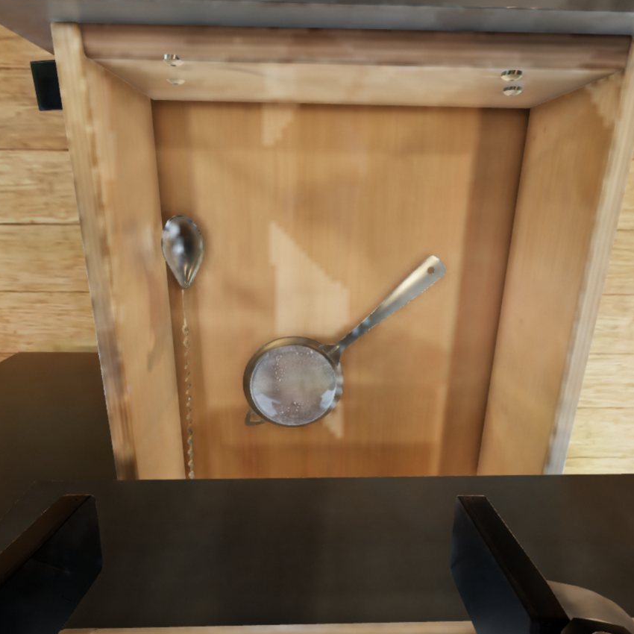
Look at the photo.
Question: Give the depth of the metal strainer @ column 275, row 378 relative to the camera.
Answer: I'd estimate 12.5 in.

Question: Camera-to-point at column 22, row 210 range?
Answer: It's about 34.4 in away.

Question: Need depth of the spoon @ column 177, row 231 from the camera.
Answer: The depth is 11.5 in.

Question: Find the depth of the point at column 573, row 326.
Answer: Roughly 9.3 in.

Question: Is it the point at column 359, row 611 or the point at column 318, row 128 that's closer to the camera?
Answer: The point at column 359, row 611 sits closer.

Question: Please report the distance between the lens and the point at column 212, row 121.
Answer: The camera is 11.3 in from the point at column 212, row 121.

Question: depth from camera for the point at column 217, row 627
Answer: That's 4.2 in.

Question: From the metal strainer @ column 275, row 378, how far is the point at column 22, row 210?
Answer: Somewhere around 32.4 in.

